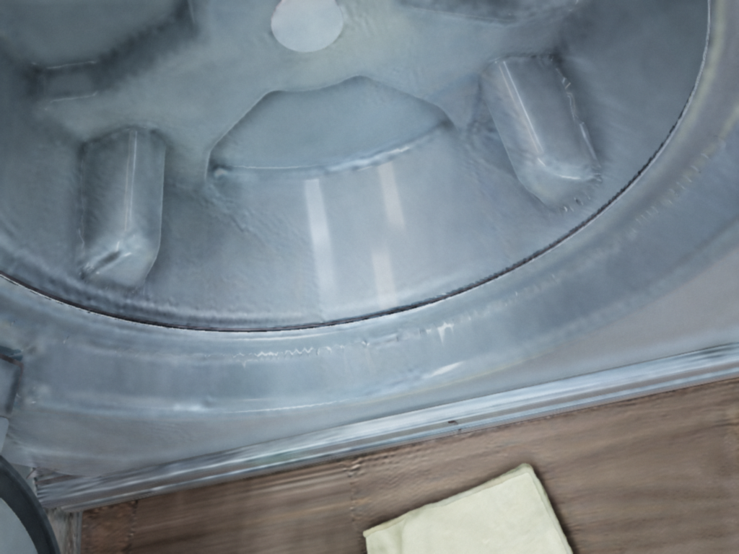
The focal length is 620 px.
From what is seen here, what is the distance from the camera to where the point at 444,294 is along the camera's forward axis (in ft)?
0.959

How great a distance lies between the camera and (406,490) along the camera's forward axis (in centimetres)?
35.8

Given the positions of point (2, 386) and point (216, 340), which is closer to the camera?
point (2, 386)

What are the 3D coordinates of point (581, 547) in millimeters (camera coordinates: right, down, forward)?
(114, 145, 332)

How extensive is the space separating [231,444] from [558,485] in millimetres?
183

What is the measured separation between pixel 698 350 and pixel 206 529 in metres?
0.296

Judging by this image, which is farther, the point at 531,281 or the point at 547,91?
the point at 531,281

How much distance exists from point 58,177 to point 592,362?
259 millimetres

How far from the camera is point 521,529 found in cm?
33.2

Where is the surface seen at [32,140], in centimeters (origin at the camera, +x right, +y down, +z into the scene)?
(-13.0, -5.3, 23.8)

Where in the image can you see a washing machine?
[83, 421]

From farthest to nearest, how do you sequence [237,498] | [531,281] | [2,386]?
[237,498] > [531,281] > [2,386]

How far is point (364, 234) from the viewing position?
315mm

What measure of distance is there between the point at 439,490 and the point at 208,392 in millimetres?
152

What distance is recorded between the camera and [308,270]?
0.307m

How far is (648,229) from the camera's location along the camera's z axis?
23.7cm

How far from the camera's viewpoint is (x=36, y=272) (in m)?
0.223

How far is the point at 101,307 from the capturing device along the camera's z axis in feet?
0.807
